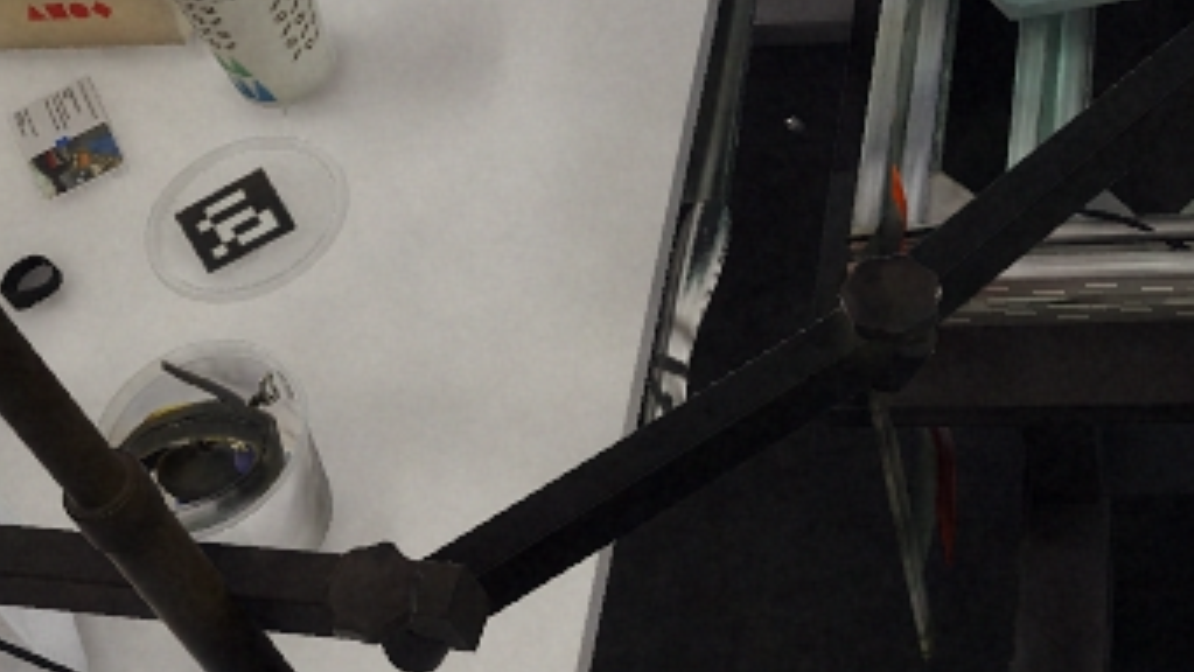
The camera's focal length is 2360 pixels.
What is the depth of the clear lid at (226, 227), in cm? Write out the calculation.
True span ≈ 11.8 cm
Endpoints: (150, 266), (342, 170)
Span in the image = √((342 − 150)² + (266 − 170)²) = 215 px
Distance from the camera = focal length × true span / span in the image = 2360 × 11.8 / 215 = 129.5 cm
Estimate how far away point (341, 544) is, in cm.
116.9
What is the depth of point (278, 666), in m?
0.82
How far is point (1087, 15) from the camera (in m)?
1.25
